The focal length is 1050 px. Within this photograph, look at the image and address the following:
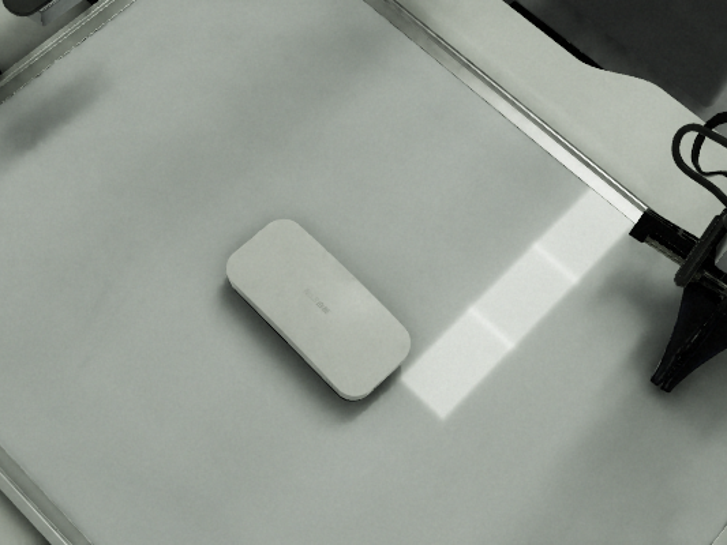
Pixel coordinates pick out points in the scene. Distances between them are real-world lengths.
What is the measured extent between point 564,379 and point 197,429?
0.24 metres

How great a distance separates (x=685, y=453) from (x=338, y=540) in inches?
9.06

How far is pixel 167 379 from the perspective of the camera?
681 mm

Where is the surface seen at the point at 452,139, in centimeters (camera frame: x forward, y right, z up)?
(75.7, 6.4, 9.6)

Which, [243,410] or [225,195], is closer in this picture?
[243,410]

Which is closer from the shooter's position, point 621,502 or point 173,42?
point 621,502

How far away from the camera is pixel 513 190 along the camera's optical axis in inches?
29.28

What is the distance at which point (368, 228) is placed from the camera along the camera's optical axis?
0.73 meters

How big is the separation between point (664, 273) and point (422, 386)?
0.621ft

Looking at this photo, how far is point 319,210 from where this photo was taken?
731 mm

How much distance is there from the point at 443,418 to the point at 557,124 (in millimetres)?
248

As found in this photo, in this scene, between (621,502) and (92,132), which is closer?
(621,502)

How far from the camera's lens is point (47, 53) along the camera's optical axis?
76.9 centimetres

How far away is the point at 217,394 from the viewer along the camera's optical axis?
0.68 metres

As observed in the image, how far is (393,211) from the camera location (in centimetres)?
73.3

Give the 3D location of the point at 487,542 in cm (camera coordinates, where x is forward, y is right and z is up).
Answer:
(65.0, 7.7, -16.8)

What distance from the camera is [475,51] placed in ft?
2.64
